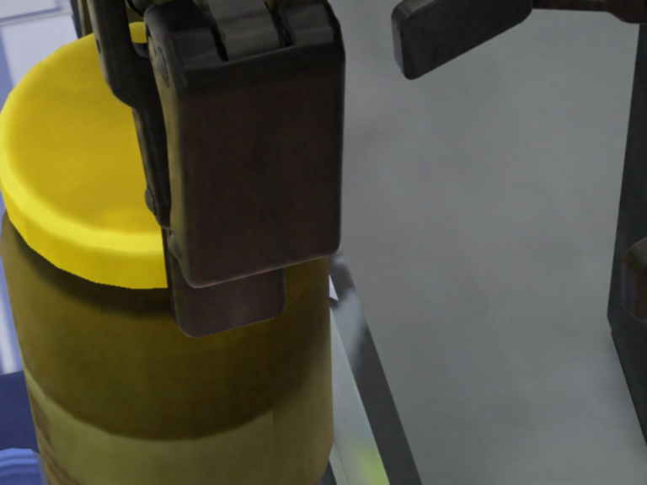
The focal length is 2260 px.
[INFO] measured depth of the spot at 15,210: 443 mm
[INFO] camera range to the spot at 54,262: 442 mm
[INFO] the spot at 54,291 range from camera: 451 mm
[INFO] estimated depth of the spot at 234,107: 351 mm
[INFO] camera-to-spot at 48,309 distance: 454 mm
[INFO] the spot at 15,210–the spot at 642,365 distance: 1046 mm
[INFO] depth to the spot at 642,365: 1452 mm
